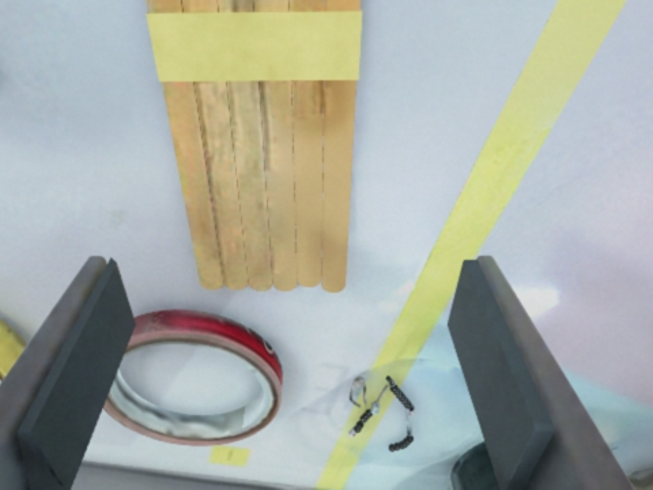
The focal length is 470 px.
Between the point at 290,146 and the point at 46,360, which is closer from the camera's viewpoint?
the point at 46,360

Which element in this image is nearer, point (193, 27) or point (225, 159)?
point (193, 27)

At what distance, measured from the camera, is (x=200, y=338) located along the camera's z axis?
189 mm

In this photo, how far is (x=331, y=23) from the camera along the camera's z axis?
13.1 centimetres

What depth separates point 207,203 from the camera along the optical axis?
164 millimetres

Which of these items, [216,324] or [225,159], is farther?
[216,324]

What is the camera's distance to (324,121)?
0.148 m

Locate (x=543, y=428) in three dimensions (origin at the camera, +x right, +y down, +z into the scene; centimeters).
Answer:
(3.4, 2.8, 7.5)

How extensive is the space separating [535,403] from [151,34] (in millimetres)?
130

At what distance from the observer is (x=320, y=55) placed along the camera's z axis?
5.36 inches

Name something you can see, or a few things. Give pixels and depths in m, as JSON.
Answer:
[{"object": "popsicle stick panel", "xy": [203, 59], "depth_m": 0.136}, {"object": "black bead bracelet", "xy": [406, 400], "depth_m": 0.234}, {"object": "red tape roll", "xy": [204, 331], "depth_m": 0.190}]

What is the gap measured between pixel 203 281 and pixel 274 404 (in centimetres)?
7.2

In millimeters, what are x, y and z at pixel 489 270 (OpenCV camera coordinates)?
(35, 5, 105)

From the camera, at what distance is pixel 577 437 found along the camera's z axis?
0.239ft

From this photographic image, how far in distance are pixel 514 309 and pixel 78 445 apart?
0.088 m

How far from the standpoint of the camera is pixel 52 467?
0.257 feet

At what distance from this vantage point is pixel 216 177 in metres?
0.159
